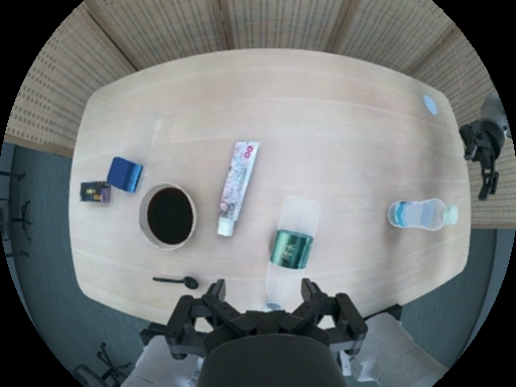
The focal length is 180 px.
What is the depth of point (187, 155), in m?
0.34
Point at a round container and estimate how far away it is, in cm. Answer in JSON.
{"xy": [165, 203], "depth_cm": 30.1}
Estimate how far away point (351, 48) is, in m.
0.58
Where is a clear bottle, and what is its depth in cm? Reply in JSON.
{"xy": [280, 288], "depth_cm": 26.1}
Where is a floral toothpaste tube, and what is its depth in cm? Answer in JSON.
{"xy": [241, 167], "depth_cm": 32.1}
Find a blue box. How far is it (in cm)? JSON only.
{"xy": [126, 171], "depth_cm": 29.5}
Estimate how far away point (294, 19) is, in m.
0.47
